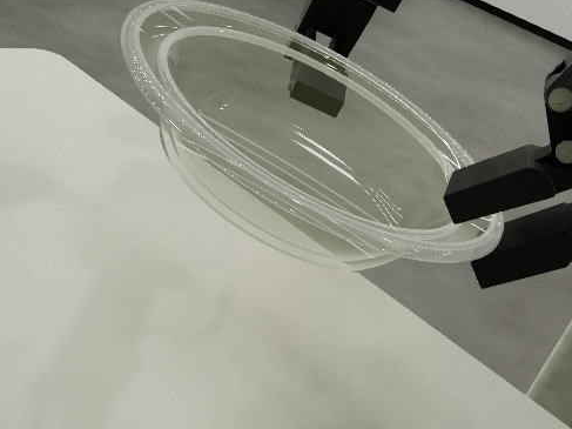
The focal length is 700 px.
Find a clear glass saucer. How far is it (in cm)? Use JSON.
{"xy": [287, 119], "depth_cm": 18.5}
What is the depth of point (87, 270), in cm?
38.1
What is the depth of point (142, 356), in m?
0.34
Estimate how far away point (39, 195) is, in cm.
42.8
